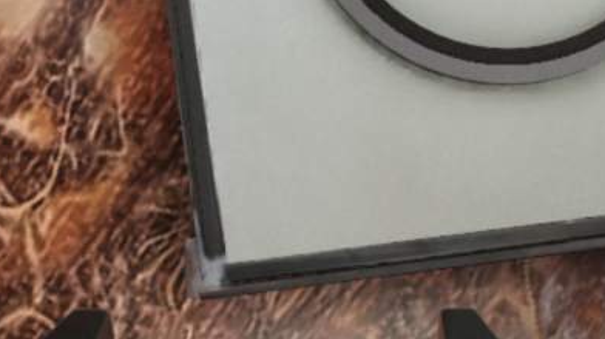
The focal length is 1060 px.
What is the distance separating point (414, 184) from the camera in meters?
0.227

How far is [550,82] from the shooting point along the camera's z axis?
0.742 ft

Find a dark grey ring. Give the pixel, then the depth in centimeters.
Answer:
(426, 51), 22.2 centimeters

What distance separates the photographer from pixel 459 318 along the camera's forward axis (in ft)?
0.389

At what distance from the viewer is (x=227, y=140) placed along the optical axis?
0.230 meters

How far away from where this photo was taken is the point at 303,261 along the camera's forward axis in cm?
22.8

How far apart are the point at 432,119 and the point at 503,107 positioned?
0.051 feet

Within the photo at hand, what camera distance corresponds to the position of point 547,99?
226mm

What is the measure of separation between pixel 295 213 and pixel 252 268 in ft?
0.050

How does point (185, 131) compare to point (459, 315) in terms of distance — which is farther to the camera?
point (185, 131)

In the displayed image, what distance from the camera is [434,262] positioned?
22.5 cm

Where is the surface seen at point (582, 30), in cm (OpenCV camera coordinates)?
(6.1, -3.0, 22.6)

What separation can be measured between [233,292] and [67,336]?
0.364 ft

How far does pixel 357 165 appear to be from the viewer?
22.8 centimetres

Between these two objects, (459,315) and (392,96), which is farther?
(392,96)

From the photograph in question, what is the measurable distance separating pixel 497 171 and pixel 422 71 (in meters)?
0.027

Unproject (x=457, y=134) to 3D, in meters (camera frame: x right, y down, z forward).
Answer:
(0.034, -0.008, 0.227)
